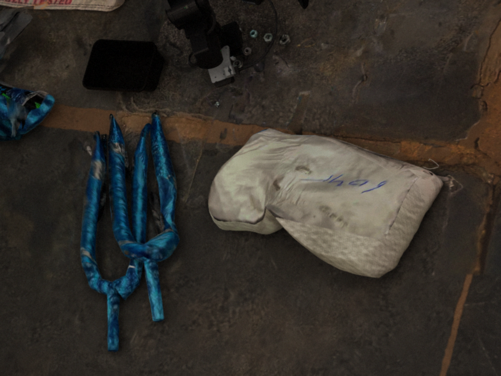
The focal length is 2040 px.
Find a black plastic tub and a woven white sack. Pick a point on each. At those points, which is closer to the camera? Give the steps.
Black plastic tub: pixel (143, 73), depth ≈ 460.1 cm
Woven white sack: pixel (362, 205), depth ≈ 410.1 cm
Compare the depths: 410.1 < 460.1
Closer: woven white sack
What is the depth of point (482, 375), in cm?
398.3
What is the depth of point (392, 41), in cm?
435.9
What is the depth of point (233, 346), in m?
4.244
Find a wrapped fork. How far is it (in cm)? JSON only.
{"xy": [87, 256], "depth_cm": 442.4}
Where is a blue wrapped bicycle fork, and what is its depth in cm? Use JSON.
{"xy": [125, 241], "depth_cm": 437.5}
